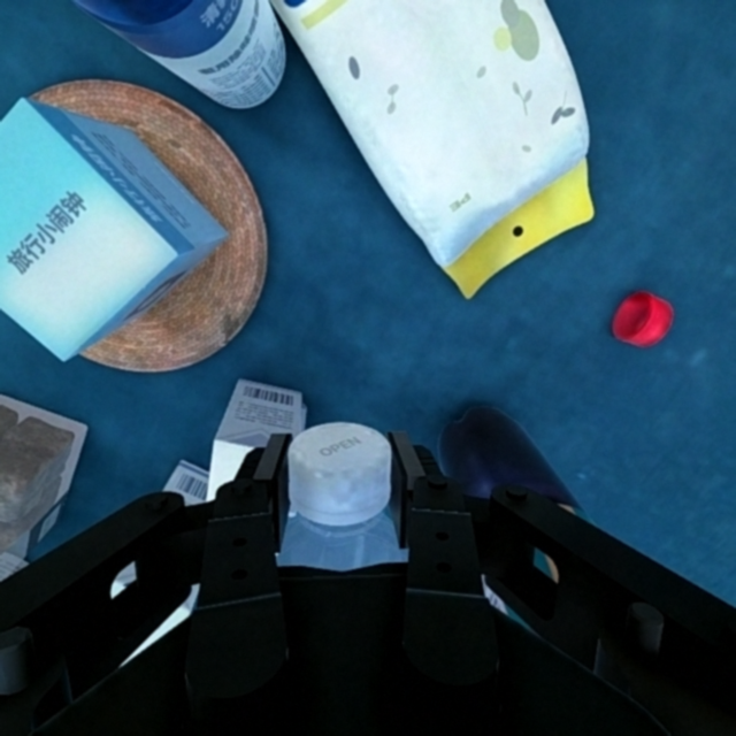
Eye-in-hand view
**Question:** I want the depth gap: how far behind point 58,255 is point 208,308?
**Answer:** approx. 3.7 inches

**Question:** Tell me the distance from the viewpoint to the light blue box at pixel 96,201.
**Answer:** approx. 6.5 inches

**Question:** Point 177,158 is further than point 168,208 by how much?
**Answer:** approx. 1.5 inches

**Question:** Estimate the distance that separates point 208,308 and the light blue box at pixel 96,201.
**Answer:** approx. 4.1 inches

**Question:** depth from camera for point 336,588
**Answer:** approx. 3.1 inches

**Question:** Measure point 554,529 to point 58,255, straight line.
**Answer:** approx. 7.6 inches

**Question:** I want to know how far point 554,529 is from the camera.
**Answer:** approx. 3.7 inches

